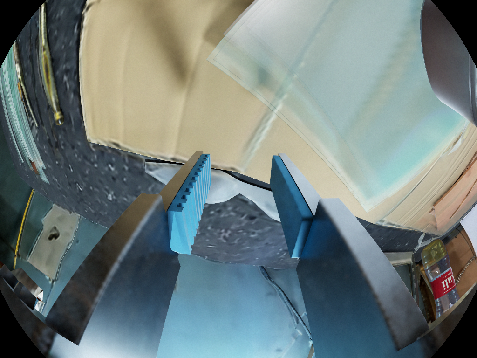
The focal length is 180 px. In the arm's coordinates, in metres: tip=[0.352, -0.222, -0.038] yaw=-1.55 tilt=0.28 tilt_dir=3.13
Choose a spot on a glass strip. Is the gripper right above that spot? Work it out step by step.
Glass strip: at (43, 177)
Going straight down, the gripper lands at: (241, 131)
Error right in the image ≈ -0.296 m
Error up in the image ≈ -0.052 m
Image right, in the arm's axes = (cos(yaw), sin(yaw)) = (cos(-1.55), sin(-1.55)) = (0.021, -1.000)
Image up, in the arm's axes = (-sin(yaw), cos(yaw)) = (1.000, 0.021)
Move = error right × image right + error up × image up = -0.296 × (0.021, -1.000) + (-0.052) × (1.000, 0.021) = (-0.058, 0.295) m
Goal = tip + move = (0.352, -0.222) + (-0.058, 0.295) = (0.294, 0.073) m
Length of the move = √((-0.058)² + 0.295²) = 0.301 m
Lined up (within 0.02 m)? 0.301 ≥ 0.02, so no
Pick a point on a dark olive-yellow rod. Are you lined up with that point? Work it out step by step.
Dark olive-yellow rod: at (53, 93)
Going straight down, the gripper lands at: (241, 131)
Error right in the image ≈ -0.164 m
Error up in the image ≈ 0.051 m
Image right, in the arm's axes = (cos(yaw), sin(yaw)) = (cos(-1.55), sin(-1.55)) = (0.021, -1.000)
Image up, in the arm's axes = (-sin(yaw), cos(yaw)) = (1.000, 0.021)
Move = error right × image right + error up × image up = -0.164 × (0.021, -1.000) + 0.051 × (1.000, 0.021) = (0.048, 0.165) m
Goal = tip + move = (0.352, -0.222) + (0.048, 0.165) = (0.400, -0.057) m
Length of the move = √(0.048² + 0.165²) = 0.172 m
Lined up (within 0.02 m)? 0.172 ≥ 0.02, so no
